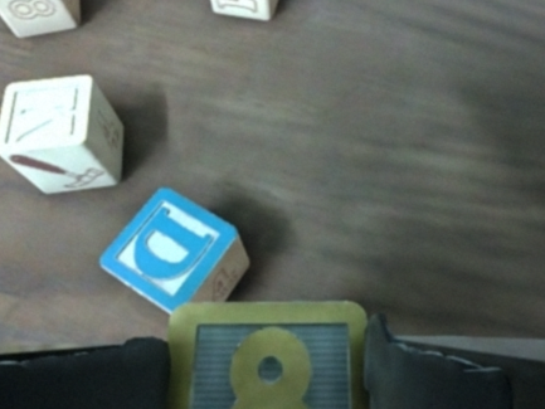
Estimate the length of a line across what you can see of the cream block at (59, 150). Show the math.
Actual span ≈ 4.2 cm
Edge pixels: (52, 79), (64, 191)
Apparent span = sqrt((64 - 52)^2 + (191 - 79)^2) = 113 px
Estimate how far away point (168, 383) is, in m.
0.062
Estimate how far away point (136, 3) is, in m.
0.219
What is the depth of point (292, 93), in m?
0.194
